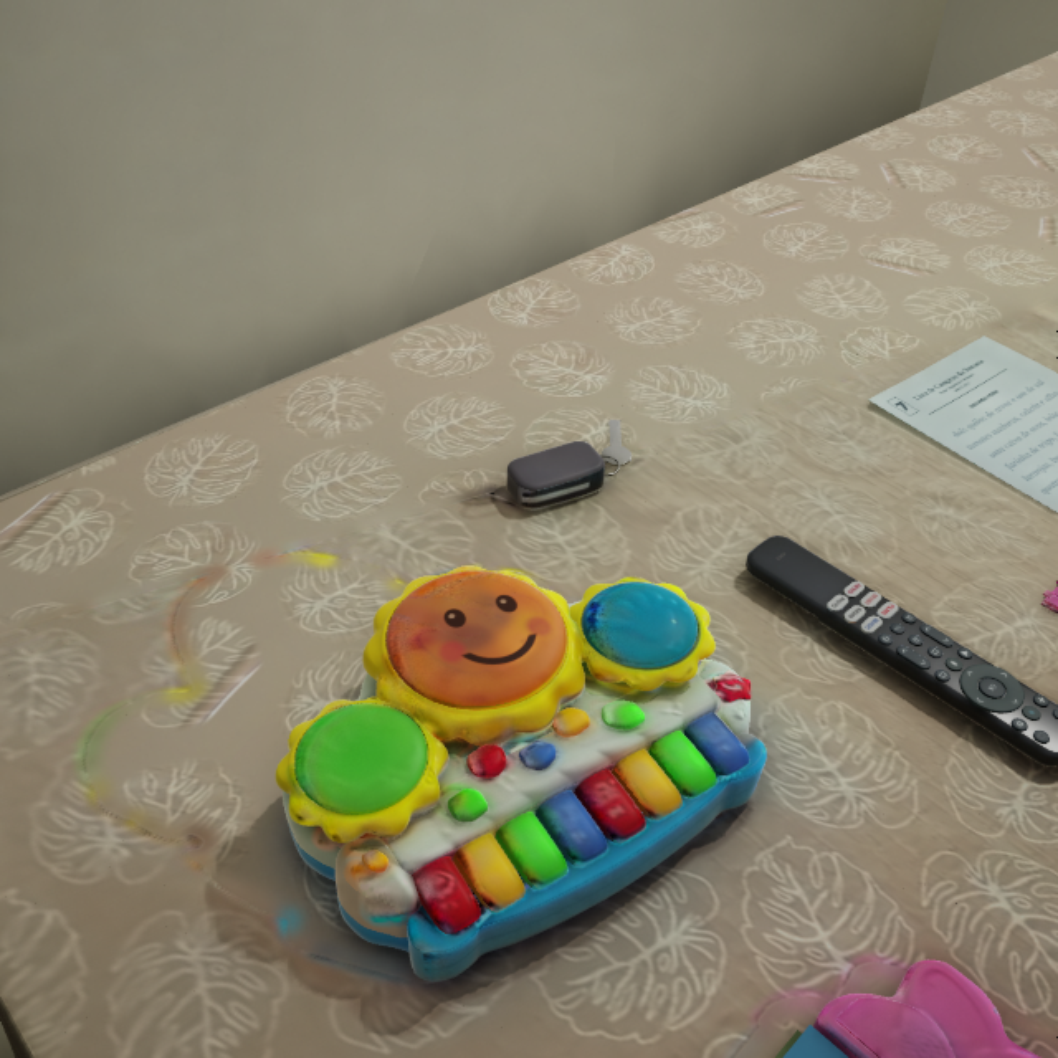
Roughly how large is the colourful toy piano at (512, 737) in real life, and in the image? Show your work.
Real size ~ 23.8 cm
Edges: (314, 870), (705, 609)
Size in pixels = sqrt((705 - 314)**2 + (870 - 609)**2) = 470 px
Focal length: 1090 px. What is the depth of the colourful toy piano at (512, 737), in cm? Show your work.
Depth = focal length * real size / size in pixels = 1090 * 23.8 / 470 = 55.2 cm
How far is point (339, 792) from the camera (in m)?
0.494
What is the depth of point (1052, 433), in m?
0.802
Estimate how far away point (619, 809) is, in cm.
51.2
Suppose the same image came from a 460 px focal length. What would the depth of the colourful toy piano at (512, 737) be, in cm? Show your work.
Depth = focal length * real size / size in pixels = 460 * 23.8 / 470 = 23.3 cm
